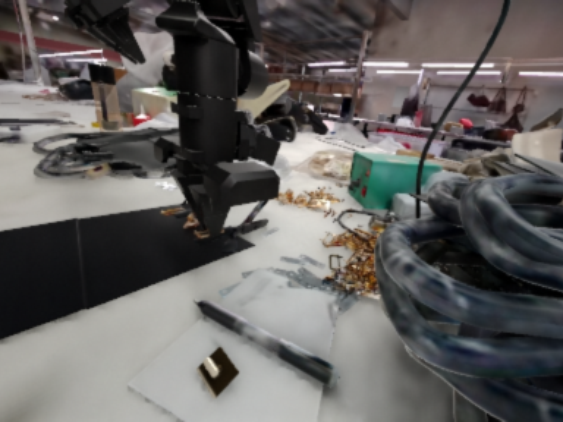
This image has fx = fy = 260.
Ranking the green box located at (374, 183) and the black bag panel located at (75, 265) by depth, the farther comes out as the green box.
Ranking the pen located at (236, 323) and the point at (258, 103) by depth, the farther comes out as the point at (258, 103).
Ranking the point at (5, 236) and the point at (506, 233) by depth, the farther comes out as the point at (5, 236).
